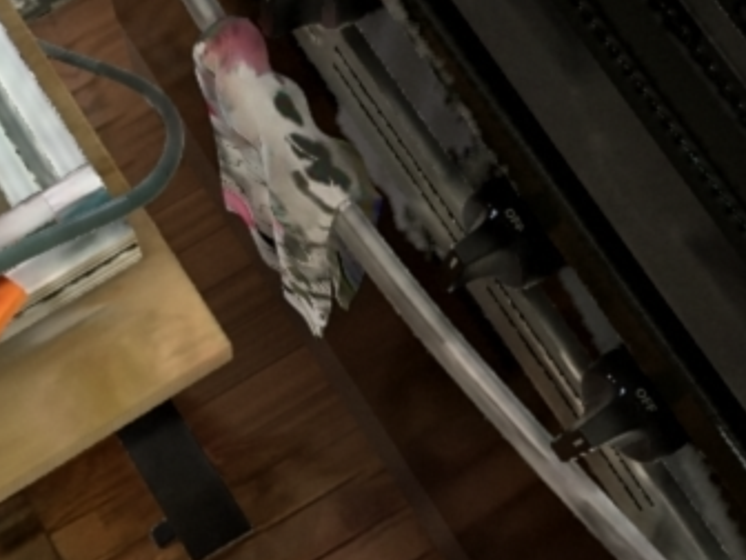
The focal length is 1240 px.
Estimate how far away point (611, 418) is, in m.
0.52
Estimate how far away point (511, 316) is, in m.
0.65
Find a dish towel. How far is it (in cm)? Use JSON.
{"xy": [300, 170], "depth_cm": 64.4}
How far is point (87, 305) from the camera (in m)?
0.56
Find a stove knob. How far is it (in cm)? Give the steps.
Position in the image: (511, 230)
Edges: (462, 215), (515, 291)
Apparent size = sqrt((515 - 462)^2 + (291 - 215)^2) = 93 px
Physical size ≈ 4.4 cm
Distance from the camera = focal length * physical size / apparent size = 1240 * 4.4 / 93 = 58.7 cm
